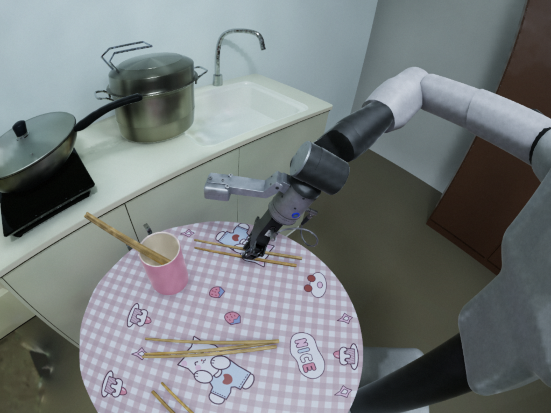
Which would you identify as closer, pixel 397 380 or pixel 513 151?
pixel 513 151

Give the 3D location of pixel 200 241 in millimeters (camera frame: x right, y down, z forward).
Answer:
(-178, 83, 644)

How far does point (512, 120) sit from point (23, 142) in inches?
41.71

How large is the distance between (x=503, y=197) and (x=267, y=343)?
1721mm

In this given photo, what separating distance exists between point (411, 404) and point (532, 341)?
422 millimetres

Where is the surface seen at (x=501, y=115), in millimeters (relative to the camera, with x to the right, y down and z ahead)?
(368, -148, 334)

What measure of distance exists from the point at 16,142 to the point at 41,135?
0.08 meters

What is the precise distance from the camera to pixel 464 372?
0.35 meters

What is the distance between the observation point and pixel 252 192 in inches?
17.60

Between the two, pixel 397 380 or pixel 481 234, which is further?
pixel 481 234

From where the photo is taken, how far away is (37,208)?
0.51 metres

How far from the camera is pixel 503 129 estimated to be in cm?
33.5

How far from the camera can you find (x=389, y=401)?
22.20 inches

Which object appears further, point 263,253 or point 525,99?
point 525,99

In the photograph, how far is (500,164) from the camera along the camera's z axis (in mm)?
1288

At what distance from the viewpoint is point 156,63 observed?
0.69m

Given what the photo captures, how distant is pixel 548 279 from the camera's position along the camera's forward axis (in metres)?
0.20
